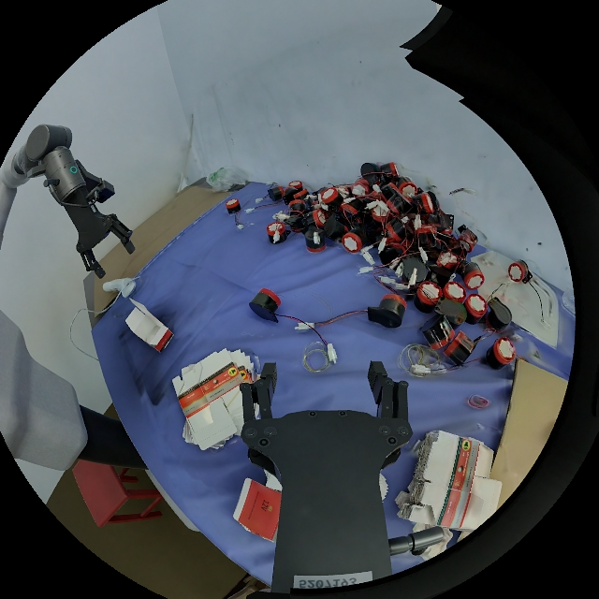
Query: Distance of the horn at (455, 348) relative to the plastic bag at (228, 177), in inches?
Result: approximately 41.1 in
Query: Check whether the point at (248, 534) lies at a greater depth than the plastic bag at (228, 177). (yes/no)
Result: no
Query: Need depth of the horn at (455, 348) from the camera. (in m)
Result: approximately 0.315 m
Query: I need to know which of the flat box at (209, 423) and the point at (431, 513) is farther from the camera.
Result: the flat box at (209, 423)
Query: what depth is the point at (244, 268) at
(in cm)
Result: approximately 57.8 cm
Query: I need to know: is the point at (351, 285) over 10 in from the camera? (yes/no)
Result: yes
